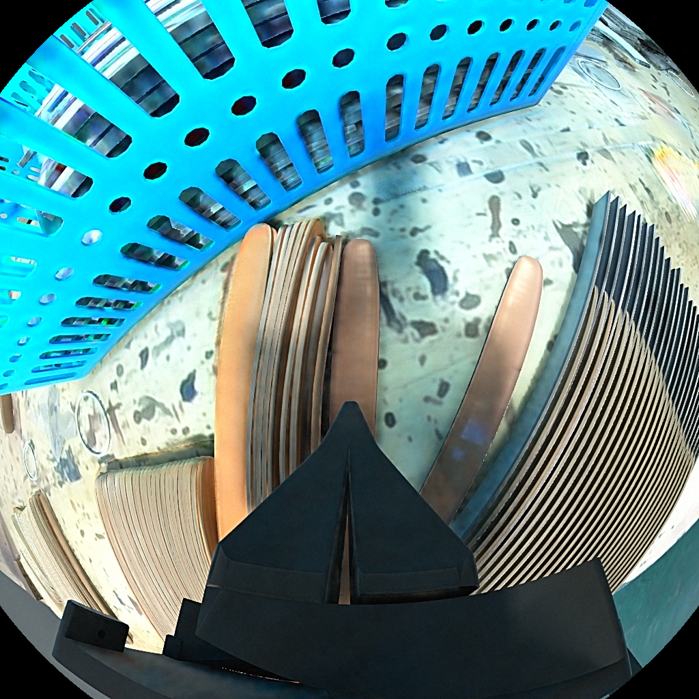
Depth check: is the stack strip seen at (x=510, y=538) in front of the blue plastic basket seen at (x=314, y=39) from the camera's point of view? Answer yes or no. no
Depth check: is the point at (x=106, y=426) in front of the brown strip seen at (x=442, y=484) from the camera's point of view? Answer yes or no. no
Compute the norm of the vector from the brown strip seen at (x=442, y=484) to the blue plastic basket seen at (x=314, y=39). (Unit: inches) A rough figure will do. 7
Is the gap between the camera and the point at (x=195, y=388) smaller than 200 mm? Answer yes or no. yes
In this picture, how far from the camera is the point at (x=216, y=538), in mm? 130
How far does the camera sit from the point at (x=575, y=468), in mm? 97
